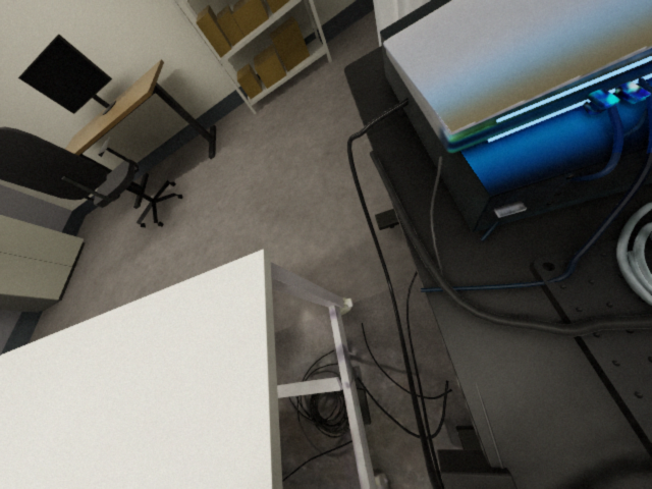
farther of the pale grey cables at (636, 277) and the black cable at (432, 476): The black cable
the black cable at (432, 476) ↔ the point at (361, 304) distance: 0.790 metres
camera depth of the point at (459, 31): 0.278 metres
